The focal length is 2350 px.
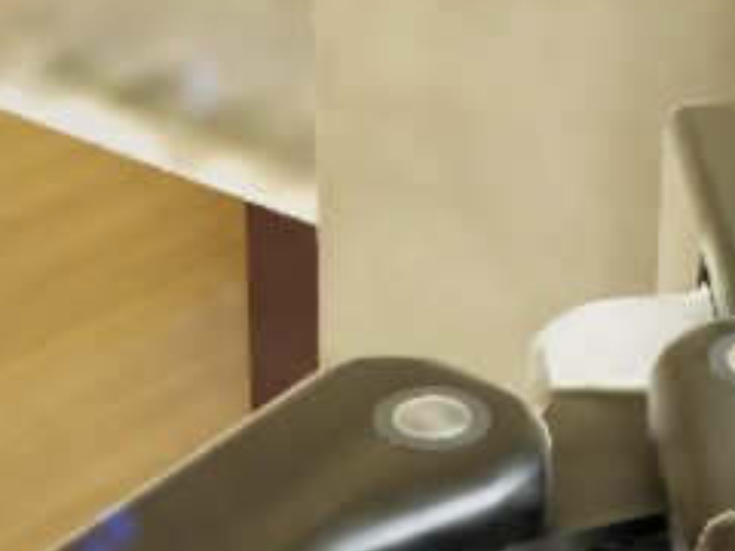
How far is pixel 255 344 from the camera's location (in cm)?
134.9

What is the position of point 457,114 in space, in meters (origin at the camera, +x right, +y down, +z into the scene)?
(0.009, -0.015, 0.222)

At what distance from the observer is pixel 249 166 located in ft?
1.631

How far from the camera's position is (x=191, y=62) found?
49.8cm

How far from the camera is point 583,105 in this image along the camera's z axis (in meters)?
0.212

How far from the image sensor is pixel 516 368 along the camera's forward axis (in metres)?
0.229

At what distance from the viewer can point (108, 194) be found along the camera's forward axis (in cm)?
122.2

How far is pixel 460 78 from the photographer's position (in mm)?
220

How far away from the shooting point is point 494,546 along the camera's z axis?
117 millimetres

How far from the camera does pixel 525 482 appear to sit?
0.118 m

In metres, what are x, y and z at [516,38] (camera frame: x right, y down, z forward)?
(0.014, -0.022, 0.214)

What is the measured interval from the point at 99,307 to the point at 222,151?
75.1cm

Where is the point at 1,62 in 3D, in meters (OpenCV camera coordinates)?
(-0.084, -0.049, 0.540)
